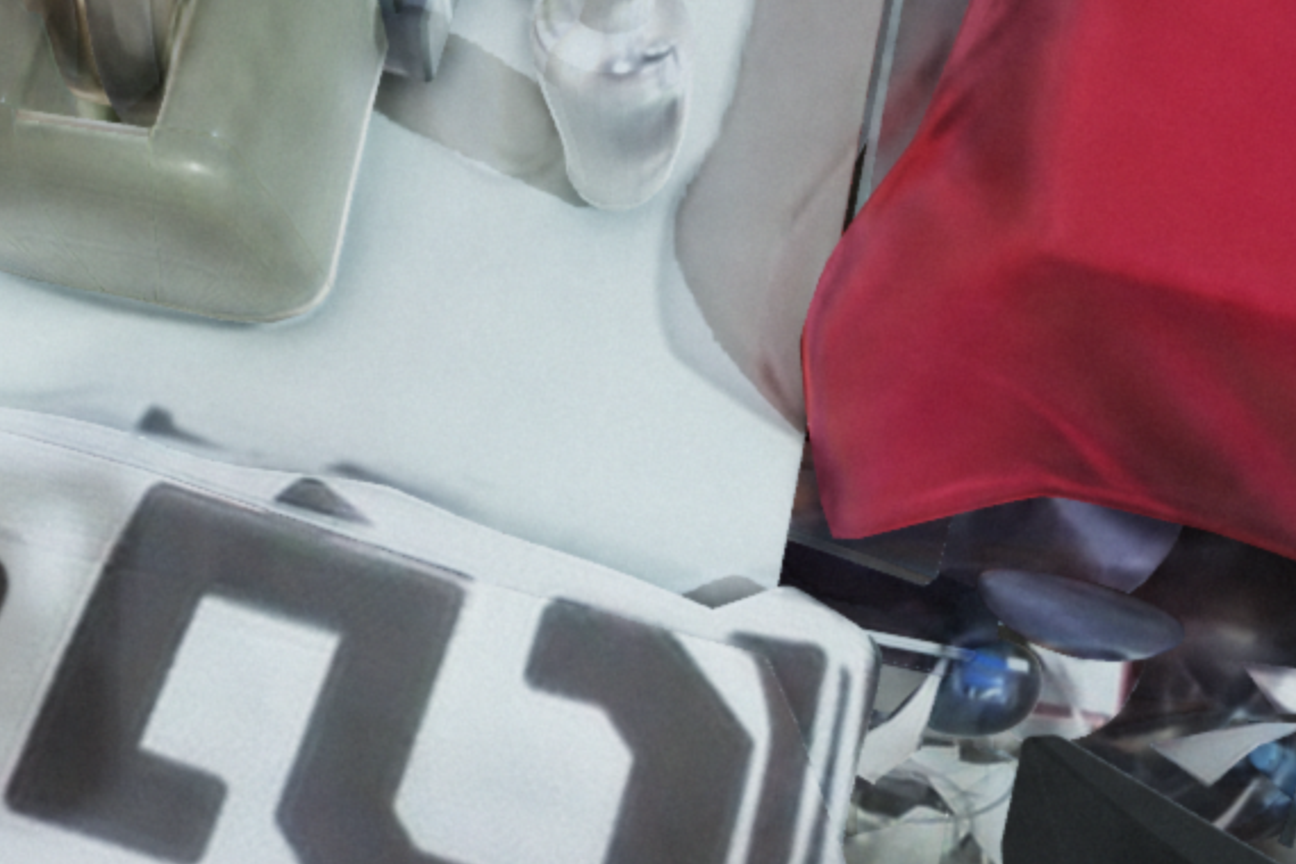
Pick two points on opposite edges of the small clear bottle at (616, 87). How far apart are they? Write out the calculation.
Actual size: about 3.6 cm
Opposite edges: (541, 87), (693, 87)
Size in the image = 693 - 541 = 152 px
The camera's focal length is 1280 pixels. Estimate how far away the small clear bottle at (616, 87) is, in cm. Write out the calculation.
Depth = focal length * actual size / size in the image = 1280 * 3.6 / 152 = 30.3 cm
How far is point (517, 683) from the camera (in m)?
0.303
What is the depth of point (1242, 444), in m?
0.305
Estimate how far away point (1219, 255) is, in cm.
26.2
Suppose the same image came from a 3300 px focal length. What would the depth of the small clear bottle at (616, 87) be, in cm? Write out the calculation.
Depth = focal length * actual size / size in the image = 3300 * 3.6 / 152 = 78.2 cm
